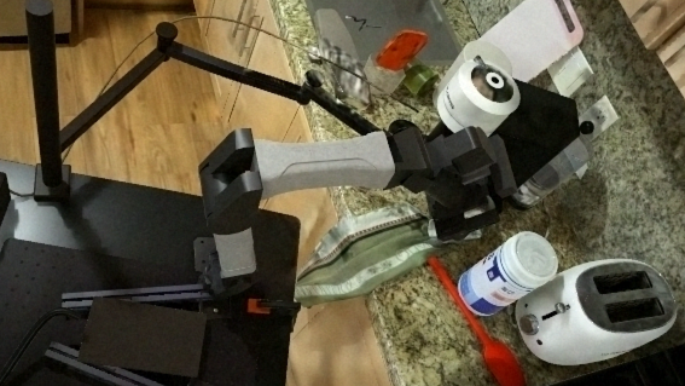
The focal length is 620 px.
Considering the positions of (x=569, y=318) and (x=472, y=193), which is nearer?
(x=472, y=193)

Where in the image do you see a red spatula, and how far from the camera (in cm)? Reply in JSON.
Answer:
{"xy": [512, 374], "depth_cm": 128.6}

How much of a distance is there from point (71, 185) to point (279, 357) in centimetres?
50.0

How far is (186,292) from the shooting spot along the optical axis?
1095 mm

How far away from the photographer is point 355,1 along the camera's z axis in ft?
6.391

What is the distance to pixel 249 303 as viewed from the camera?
3.722 ft

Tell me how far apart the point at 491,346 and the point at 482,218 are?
446mm

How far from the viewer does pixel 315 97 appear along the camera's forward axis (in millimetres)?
1225

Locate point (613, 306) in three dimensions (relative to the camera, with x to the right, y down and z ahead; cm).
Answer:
(54.8, 23.0, 126.3)

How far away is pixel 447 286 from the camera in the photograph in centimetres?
132.9

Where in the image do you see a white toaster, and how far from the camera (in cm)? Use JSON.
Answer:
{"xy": [593, 318], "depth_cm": 119.1}

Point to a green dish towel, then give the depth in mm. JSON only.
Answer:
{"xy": [378, 237], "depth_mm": 1334}

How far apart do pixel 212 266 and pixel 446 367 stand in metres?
0.518

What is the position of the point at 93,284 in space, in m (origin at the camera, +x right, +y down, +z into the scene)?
(-0.429, 0.158, 1.064)

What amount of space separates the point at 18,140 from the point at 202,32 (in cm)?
77.3

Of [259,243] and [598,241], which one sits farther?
[598,241]

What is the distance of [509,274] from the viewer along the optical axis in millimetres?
1192

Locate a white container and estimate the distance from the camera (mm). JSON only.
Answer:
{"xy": [497, 287], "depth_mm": 1233}

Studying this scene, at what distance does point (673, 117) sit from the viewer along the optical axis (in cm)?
128.7

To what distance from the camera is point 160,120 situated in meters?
2.292

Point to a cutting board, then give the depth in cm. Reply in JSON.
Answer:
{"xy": [523, 30], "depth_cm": 158.8}

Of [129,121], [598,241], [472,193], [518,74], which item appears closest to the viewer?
[472,193]
